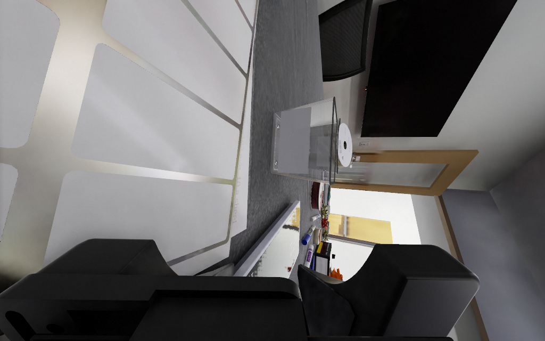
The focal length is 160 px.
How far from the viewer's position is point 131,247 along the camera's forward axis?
43 millimetres

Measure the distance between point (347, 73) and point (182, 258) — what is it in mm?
1486

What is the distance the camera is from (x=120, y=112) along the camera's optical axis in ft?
0.233

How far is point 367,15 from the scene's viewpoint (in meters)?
0.981

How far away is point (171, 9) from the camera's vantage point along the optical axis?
0.292ft

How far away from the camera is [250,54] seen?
162 mm

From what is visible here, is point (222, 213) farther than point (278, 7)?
No

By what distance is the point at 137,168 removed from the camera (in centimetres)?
7.8

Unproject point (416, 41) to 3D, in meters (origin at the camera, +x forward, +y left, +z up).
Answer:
(1.253, -1.094, 0.977)

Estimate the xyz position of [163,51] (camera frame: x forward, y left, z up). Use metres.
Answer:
(0.086, 0.057, 0.062)

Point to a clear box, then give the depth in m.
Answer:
(304, 137), 0.196 m

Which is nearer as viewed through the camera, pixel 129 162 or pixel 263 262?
pixel 129 162

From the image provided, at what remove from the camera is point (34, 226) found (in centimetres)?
5.2

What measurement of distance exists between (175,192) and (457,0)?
190.4 cm

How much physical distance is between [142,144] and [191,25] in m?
0.080

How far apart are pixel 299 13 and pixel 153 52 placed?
1.179 ft

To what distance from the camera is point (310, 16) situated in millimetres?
409

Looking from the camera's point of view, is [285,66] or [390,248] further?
[285,66]
